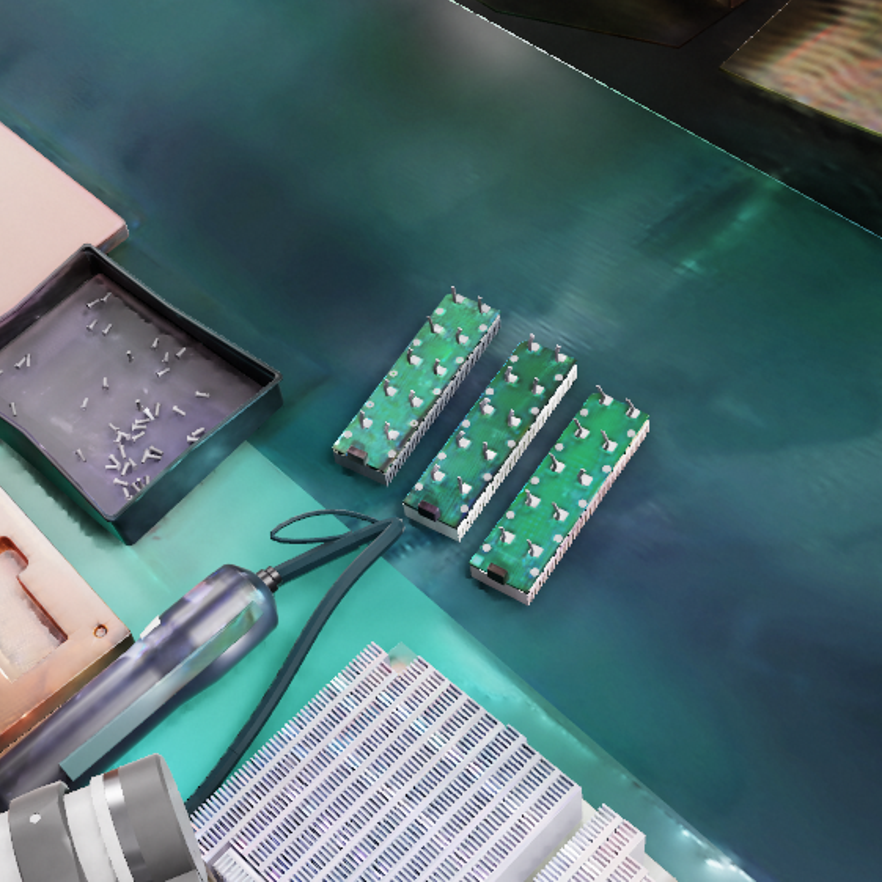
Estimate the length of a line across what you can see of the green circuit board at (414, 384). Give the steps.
Real size ≈ 4.7 cm
Edge pixels: (392, 368), (444, 405)
Size in the image = √((444 - 392)² + (405 - 368)²) = 64 px
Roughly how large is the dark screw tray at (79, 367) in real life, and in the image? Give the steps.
Real size ≈ 16.4 cm
Edge pixels: (34, 468), (173, 306)
Size in the image = √((173 - 34)² + (468 - 306)²) = 213 px
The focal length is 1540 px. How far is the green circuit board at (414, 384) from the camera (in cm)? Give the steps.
Distance = focal length · real size / size in the image = 1540 · 4.7 / 64 = 113.1 cm
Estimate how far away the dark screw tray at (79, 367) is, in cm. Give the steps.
Distance = focal length · real size / size in the image = 1540 · 16.4 / 213 = 118.6 cm
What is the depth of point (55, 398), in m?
1.185
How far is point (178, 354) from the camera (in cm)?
118.5
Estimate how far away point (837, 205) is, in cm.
117.8
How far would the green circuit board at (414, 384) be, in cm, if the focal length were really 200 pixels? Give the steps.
Distance = focal length · real size / size in the image = 200 · 4.7 / 64 = 14.7 cm
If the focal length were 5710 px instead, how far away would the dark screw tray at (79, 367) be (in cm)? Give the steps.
Distance = focal length · real size / size in the image = 5710 · 16.4 / 213 = 439.6 cm
